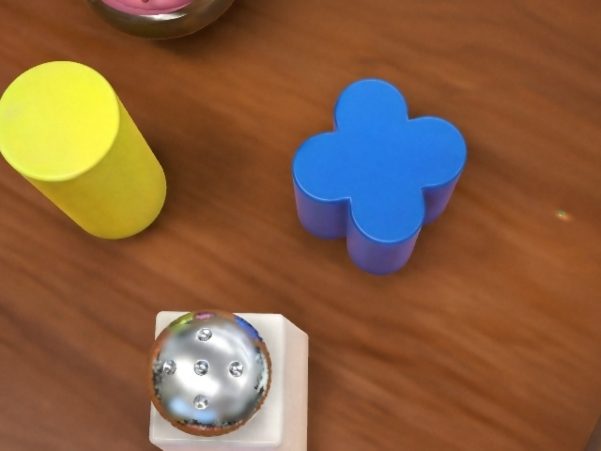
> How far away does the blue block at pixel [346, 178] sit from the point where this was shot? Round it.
9in
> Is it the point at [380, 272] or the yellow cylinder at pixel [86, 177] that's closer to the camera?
the yellow cylinder at pixel [86, 177]
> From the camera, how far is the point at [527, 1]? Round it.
11in
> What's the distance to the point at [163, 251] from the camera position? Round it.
10in
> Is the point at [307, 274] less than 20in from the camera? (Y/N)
Y
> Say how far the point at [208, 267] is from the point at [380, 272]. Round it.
2in
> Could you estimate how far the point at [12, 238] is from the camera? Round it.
10in
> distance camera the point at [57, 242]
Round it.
10in
